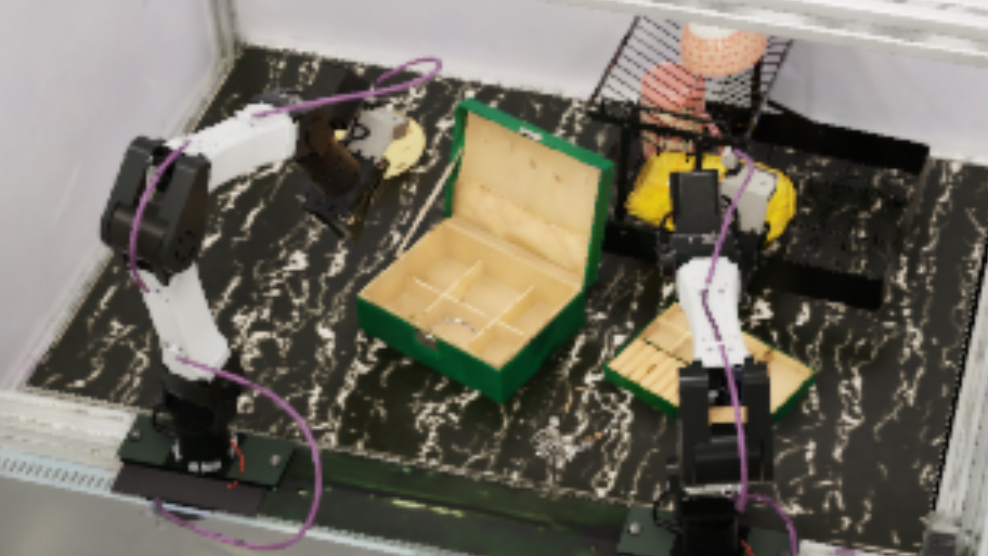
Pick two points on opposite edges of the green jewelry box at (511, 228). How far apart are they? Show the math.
Actual size ~ 32.4 cm
Edges: (438, 370), (560, 136)
Size in pixels = sqrt((560 - 438)**2 + (370 - 136)**2) = 264 px
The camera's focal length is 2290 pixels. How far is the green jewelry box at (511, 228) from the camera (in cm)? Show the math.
Distance = focal length * actual size / size in pixels = 2290 * 32.4 / 264 = 281.0 cm
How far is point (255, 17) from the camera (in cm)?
334.5
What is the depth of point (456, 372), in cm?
280.8
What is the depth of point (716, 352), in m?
2.290
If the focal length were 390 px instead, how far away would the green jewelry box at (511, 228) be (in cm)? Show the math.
Distance = focal length * actual size / size in pixels = 390 * 32.4 / 264 = 47.9 cm
